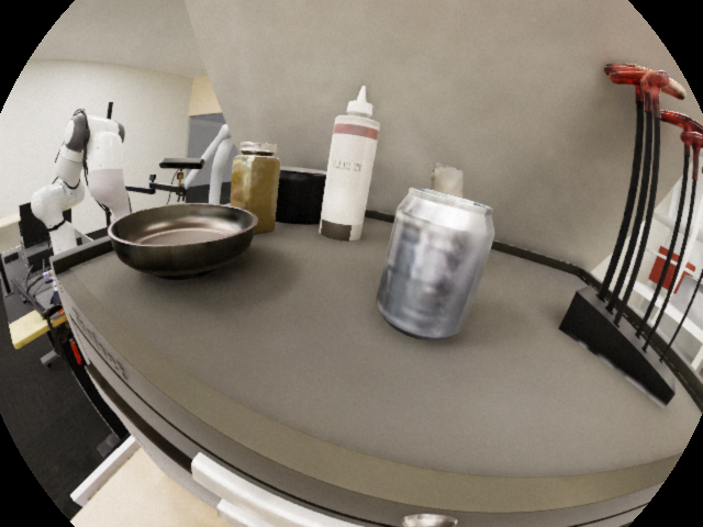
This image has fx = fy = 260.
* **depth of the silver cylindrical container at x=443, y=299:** 141 millimetres.
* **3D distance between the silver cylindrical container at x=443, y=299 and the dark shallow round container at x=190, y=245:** 154 millimetres.
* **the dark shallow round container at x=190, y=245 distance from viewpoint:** 141 millimetres.
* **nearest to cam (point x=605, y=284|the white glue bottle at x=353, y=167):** Point x=605, y=284.
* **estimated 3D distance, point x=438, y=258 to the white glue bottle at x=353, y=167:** 192 millimetres.
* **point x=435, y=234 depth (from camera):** 132 millimetres.
